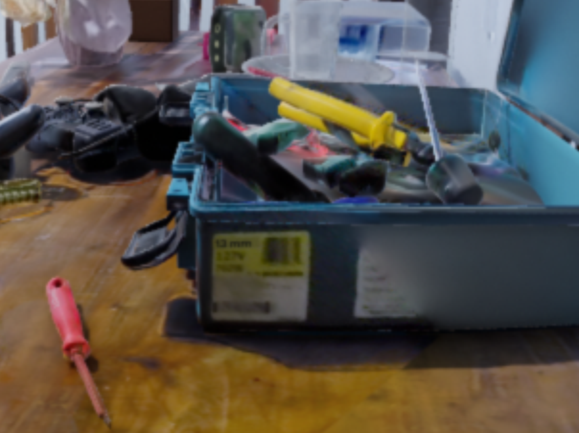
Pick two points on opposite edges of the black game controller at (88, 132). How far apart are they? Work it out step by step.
Actual size ≈ 7.0 cm
Opposite edges: (76, 166), (99, 103)
Apparent size = √((99 − 76)² + (166 − 103)²) = 67 px
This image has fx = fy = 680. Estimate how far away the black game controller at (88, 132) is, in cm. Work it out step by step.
Depth = focal length × actual size ÷ apparent size = 680 × 7.0 ÷ 67 = 71.0 cm
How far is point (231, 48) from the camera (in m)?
1.04
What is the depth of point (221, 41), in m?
1.04
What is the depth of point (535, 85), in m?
0.60
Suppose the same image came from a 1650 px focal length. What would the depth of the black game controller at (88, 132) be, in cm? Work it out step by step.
Depth = focal length × actual size ÷ apparent size = 1650 × 7.0 ÷ 67 = 172.4 cm
